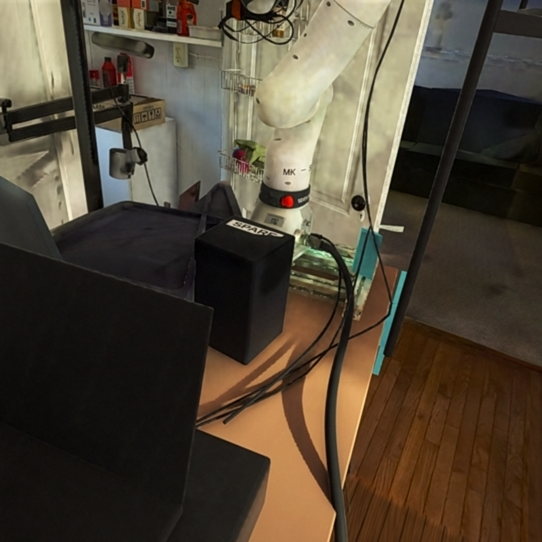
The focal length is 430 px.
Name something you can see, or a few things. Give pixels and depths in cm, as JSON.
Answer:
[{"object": "dark case", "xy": [255, 278], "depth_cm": 67.6}]

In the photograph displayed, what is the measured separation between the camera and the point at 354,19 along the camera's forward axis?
77.9cm

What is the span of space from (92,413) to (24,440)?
0.107m

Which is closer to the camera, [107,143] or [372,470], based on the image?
[372,470]

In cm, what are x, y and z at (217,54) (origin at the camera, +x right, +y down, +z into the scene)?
(-26.1, -104.9, 209.9)

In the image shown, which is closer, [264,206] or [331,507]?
[331,507]

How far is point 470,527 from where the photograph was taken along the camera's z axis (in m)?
1.371

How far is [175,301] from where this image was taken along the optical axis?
1.250 ft

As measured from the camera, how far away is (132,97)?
2099 mm

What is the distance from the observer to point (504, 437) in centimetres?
169.5

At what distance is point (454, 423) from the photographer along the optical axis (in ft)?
5.686

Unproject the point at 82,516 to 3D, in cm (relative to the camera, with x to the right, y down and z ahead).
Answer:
(-18.1, 23.6, 41.6)

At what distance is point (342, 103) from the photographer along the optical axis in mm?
1439

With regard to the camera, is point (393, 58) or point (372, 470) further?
point (372, 470)

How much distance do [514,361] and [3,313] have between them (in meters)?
2.222

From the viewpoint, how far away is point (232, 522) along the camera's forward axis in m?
0.443

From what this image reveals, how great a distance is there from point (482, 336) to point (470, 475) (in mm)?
891

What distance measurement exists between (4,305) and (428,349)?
6.570 ft
